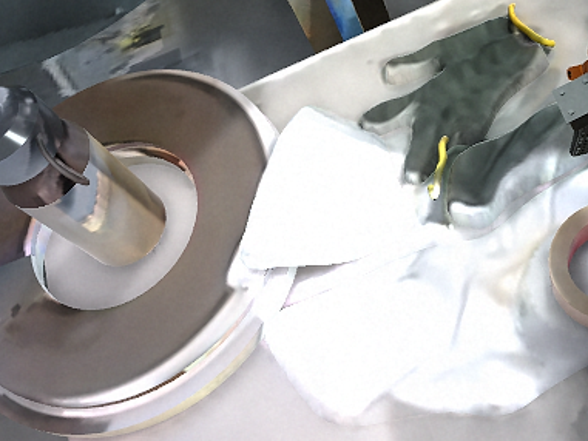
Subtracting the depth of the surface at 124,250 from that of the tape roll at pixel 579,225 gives -17 centimeters.
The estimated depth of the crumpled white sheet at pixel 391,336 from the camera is 67 centimeters.
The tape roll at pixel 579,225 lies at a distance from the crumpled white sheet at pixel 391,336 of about 19 centimeters.
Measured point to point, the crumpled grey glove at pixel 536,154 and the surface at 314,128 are 23 centimeters apart.
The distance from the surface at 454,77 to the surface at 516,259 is 21 centimeters.
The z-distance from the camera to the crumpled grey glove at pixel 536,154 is 68 centimeters.
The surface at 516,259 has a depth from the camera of 66 centimeters.
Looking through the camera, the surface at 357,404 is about 66 centimeters away.
